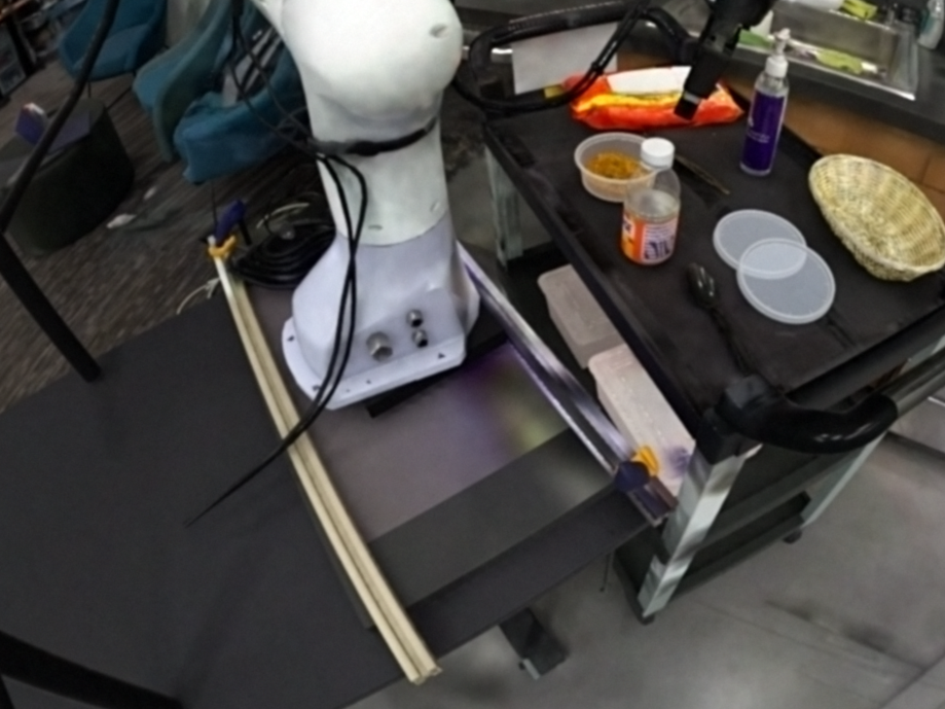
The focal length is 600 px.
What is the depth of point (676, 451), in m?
0.794
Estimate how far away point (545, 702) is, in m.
1.028
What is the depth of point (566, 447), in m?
0.571
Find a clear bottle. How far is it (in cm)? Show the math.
Position in the image: (651, 211)
Opposite edges: (624, 209), (678, 215)
Apparent size = √((678 - 624)² + (215 - 209)²) = 54 px
Physical size ≈ 6.0 cm
Depth = focal length · physical size / apparent size = 600 · 6.0 / 54 = 66.7 cm
